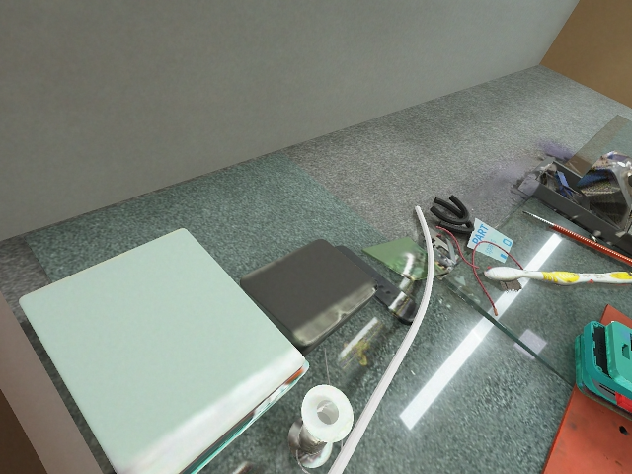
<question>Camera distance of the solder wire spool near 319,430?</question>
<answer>approximately 16 cm</answer>
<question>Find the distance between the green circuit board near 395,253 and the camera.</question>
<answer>approximately 30 cm</answer>
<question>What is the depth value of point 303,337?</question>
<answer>approximately 21 cm</answer>
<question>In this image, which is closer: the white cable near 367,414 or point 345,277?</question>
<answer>the white cable near 367,414</answer>
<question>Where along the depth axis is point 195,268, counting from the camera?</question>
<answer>approximately 21 cm</answer>
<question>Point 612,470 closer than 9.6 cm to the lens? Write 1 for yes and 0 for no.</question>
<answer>0</answer>
